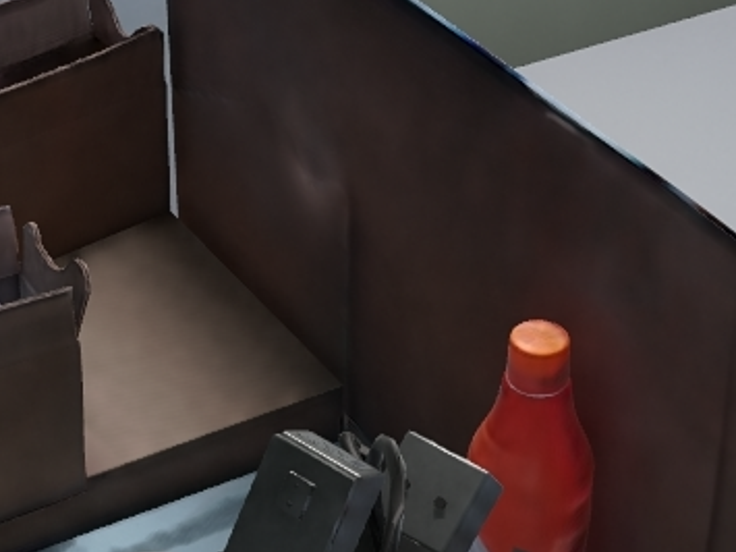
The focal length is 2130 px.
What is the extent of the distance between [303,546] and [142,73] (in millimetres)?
1083

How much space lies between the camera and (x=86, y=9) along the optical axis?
6.428 ft

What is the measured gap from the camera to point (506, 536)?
56.14 inches

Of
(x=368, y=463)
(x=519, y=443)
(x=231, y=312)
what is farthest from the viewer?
(x=231, y=312)

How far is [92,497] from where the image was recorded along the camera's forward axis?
66.03 inches

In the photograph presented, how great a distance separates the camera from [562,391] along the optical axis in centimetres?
139.2

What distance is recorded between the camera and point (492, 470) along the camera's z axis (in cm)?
141.3

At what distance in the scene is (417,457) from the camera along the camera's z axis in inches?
37.74

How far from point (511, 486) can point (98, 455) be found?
0.415 metres

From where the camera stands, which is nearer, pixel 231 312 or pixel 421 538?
pixel 421 538

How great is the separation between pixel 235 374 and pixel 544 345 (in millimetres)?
460

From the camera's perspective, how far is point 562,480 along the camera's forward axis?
55.31 inches

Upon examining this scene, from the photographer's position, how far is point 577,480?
1.411m

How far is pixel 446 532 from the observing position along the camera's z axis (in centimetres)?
94.0

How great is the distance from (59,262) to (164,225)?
109 mm

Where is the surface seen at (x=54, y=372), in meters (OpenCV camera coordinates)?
(-0.230, 0.071, 1.574)

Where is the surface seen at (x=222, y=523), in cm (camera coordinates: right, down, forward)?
(-11.4, 19.4, 167.6)

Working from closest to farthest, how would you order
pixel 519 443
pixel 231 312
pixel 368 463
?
1. pixel 368 463
2. pixel 519 443
3. pixel 231 312

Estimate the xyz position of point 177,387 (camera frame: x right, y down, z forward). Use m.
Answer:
(-0.157, 0.091, 1.760)

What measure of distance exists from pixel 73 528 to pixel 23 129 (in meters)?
0.356

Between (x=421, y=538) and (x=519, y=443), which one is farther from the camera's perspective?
(x=519, y=443)

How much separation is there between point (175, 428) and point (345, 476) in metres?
0.886
